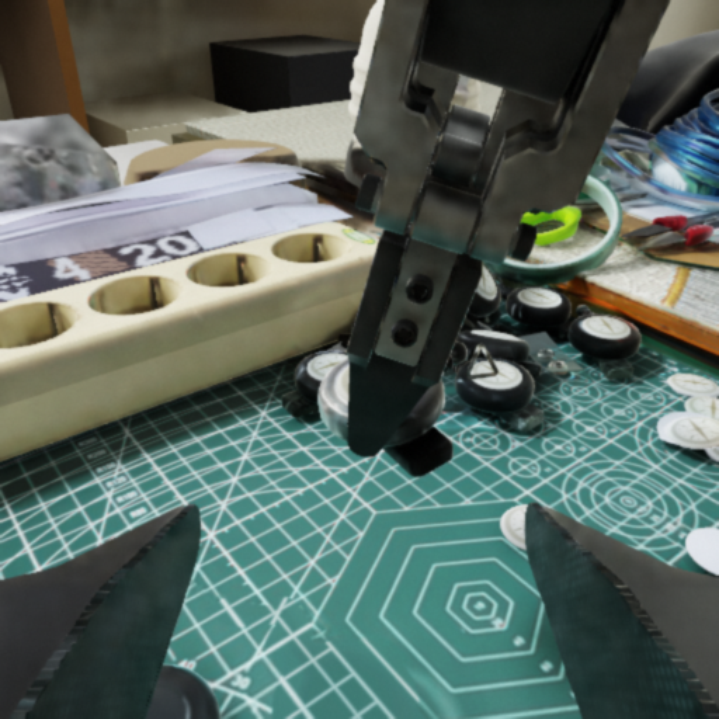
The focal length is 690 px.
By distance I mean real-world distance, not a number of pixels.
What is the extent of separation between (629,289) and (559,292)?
0.112ft

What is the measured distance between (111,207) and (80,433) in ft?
0.506

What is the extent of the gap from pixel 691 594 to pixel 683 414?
0.246 m

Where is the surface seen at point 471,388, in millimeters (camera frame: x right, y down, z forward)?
(45, 12, 281)

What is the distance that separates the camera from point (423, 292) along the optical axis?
0.431 feet

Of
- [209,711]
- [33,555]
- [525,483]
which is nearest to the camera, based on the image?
[209,711]

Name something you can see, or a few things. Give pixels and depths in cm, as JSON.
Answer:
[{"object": "blue cable coil", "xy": [674, 170], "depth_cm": 45.0}, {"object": "white round disc", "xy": [707, 431], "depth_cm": 26.9}, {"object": "pale green ring", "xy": [615, 216], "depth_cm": 37.7}, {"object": "black round dial", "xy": [610, 350], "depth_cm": 31.5}]

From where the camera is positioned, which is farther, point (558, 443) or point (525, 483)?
point (558, 443)

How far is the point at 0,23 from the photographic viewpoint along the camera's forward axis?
1.211 metres

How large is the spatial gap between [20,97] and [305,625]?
134.0 centimetres

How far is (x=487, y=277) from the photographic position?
333 millimetres

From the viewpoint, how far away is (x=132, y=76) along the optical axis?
145.3cm

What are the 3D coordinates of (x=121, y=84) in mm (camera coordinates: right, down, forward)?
(-495, -572, 1446)

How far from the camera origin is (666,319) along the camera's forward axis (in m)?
0.336

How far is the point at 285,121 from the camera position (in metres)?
0.668

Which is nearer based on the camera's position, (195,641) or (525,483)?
(195,641)

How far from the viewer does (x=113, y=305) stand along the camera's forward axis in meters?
0.312

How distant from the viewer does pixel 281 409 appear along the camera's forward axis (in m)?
0.295
